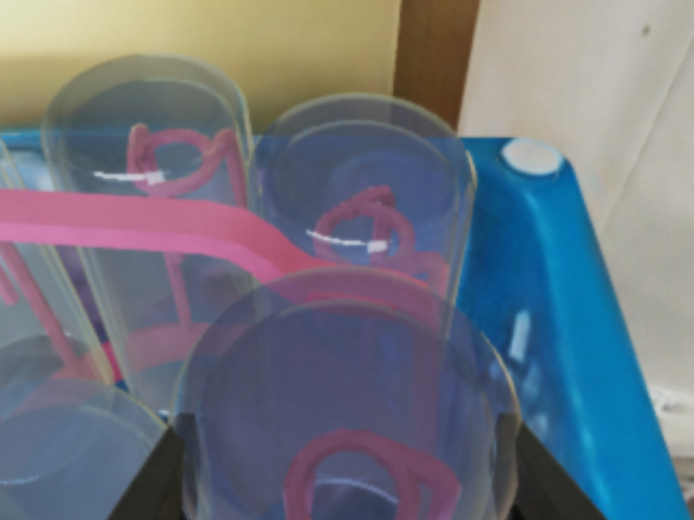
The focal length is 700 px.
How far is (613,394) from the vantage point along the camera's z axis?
0.728 ft

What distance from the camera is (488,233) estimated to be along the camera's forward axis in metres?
0.28

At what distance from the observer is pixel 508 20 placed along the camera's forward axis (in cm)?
45.2

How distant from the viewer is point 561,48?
0.36 meters

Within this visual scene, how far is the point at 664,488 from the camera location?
204 mm

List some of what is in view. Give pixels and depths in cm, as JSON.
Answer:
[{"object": "pink holder", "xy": [205, 220], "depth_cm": 14.1}, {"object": "clear glass", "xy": [284, 493], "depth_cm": 11.2}]

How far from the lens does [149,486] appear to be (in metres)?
0.10
